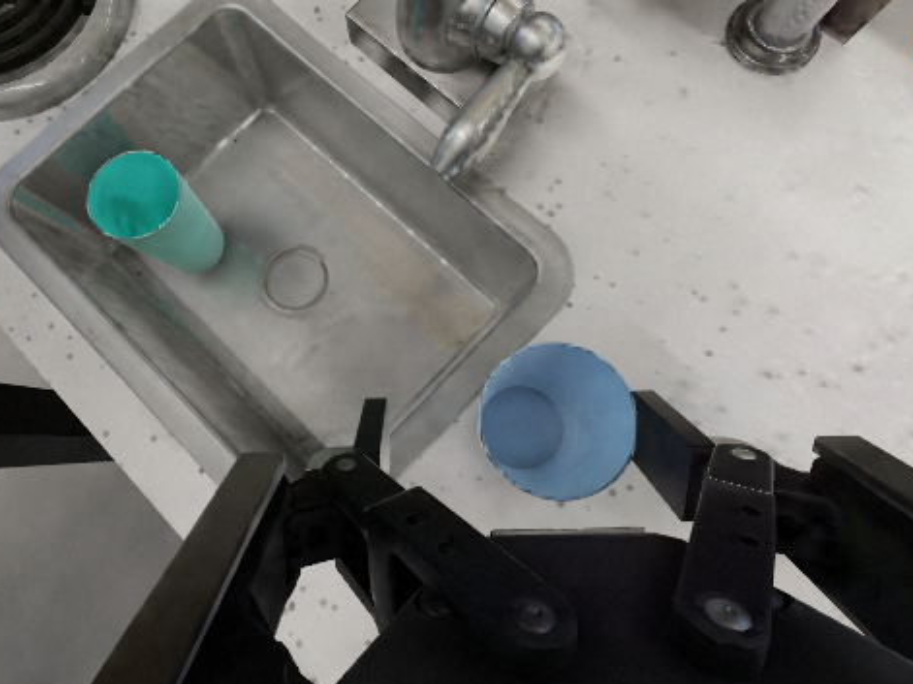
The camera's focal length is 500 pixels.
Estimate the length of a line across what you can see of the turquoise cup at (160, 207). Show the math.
Real span ≈ 4.6 cm
Edges: (138, 251), (179, 172)
Apparent span = √((179 - 138)² + (251 - 172)²) = 89 px
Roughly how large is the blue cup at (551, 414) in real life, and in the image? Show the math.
Real span ≈ 4.8 cm
Edges: (500, 363), (616, 479)
Apparent span = √((616 - 500)² + (479 - 363)²) = 164 px
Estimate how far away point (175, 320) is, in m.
0.30
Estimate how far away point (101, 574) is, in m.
0.76
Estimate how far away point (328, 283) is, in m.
0.30
